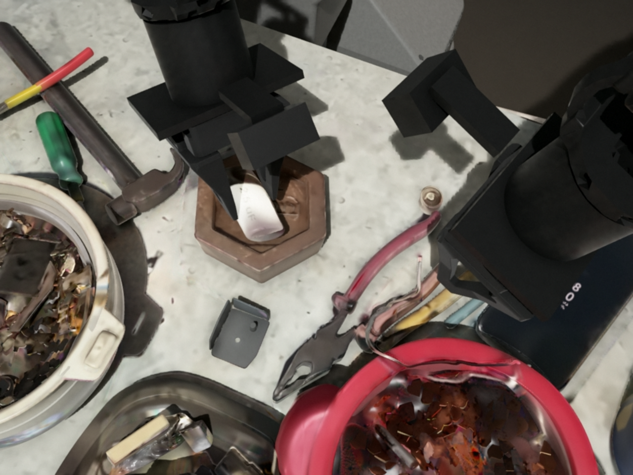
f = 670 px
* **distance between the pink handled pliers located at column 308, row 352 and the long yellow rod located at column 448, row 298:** 121 millimetres
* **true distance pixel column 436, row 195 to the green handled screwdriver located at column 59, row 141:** 319 millimetres
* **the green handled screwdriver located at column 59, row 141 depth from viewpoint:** 559 millimetres
